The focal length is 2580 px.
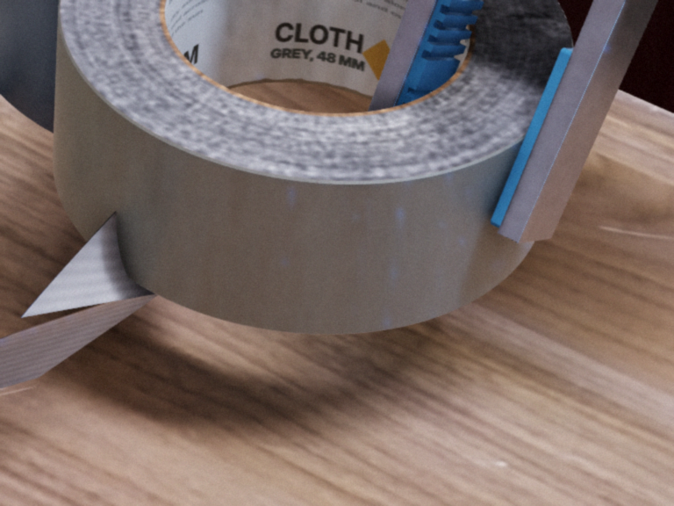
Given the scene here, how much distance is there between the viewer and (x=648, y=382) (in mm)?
683

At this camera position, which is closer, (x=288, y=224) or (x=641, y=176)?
(x=288, y=224)

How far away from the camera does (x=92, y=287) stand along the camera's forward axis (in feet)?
2.075

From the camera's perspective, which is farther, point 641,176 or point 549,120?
point 641,176

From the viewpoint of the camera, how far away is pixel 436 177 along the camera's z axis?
607 millimetres

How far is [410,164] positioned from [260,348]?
0.310 ft

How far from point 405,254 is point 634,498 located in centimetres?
9.1

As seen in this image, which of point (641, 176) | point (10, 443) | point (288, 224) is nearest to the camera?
point (288, 224)

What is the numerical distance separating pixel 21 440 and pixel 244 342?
68mm

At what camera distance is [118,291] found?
0.637 meters

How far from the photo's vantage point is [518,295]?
27.72 inches

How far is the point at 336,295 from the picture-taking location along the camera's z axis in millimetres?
623

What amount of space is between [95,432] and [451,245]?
0.344 ft

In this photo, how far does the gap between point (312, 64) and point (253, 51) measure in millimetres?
18

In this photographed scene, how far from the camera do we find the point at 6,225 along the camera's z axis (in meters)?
0.709

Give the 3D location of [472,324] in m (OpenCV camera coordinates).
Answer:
(0.037, 0.019, 0.694)

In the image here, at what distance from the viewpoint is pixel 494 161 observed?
616 mm

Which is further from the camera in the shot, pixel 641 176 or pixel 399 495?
pixel 641 176

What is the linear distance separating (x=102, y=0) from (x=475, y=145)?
0.341 ft

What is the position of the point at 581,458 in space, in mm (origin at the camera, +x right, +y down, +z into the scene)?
(63, 53, 660)

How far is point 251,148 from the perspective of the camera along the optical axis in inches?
23.86

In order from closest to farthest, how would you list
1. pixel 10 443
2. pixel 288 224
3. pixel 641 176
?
1. pixel 288 224
2. pixel 10 443
3. pixel 641 176

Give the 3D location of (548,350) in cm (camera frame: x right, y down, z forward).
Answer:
(5.6, 2.6, 68.9)
